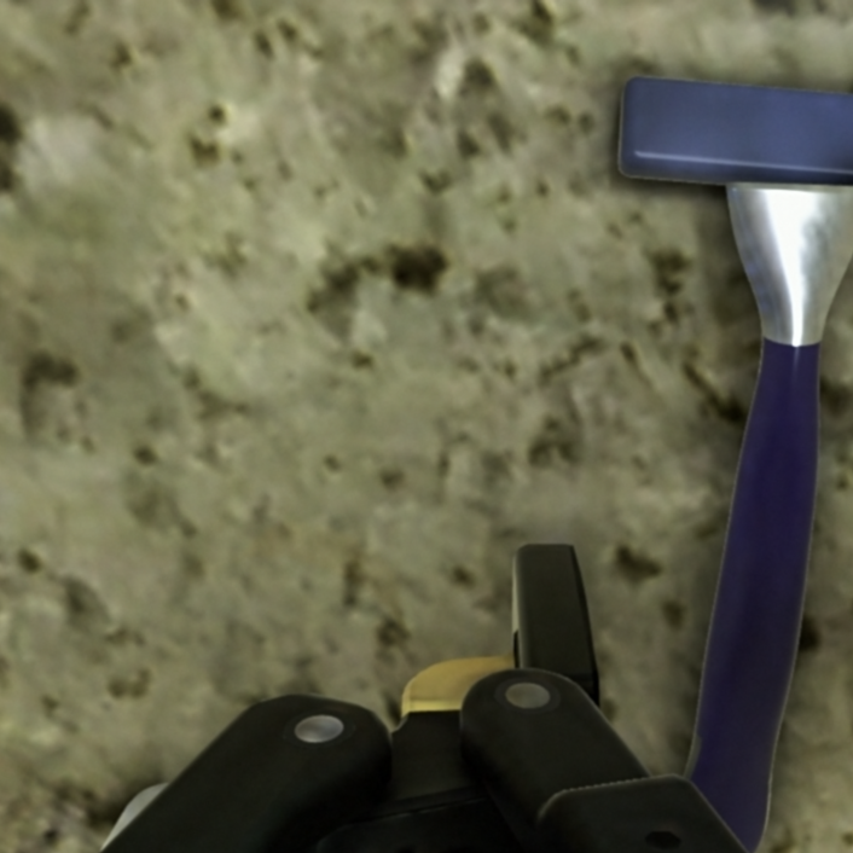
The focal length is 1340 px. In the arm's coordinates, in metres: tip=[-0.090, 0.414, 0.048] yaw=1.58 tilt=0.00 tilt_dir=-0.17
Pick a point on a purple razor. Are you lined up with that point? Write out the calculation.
Purple razor: pixel (820, 189)
Going straight down, the gripper lands at: (702, 511)
Error right in the picture ≈ 0.009 m
Error up in the picture ≈ 0.051 m
Picture right, in the arm's axes = (cos(yaw), sin(yaw)) = (cos(1.58), sin(1.58)) = (-0.009, 1.000)
Picture up, in the arm's axes = (-sin(yaw), cos(yaw)) = (-1.000, -0.009)
Move = error right × picture right + error up × picture up = 0.009 × (-0.009, 1.000) + 0.051 × (-1.000, -0.009) = (-0.051, 0.009) m
Goal = tip + move = (-0.090, 0.414) + (-0.051, 0.009) = (-0.141, 0.423) m
Distance to move = √((-0.051)² + 0.009²) = 0.052 m
Lined up (within 0.02 m)? 0.052 ≥ 0.02, so no
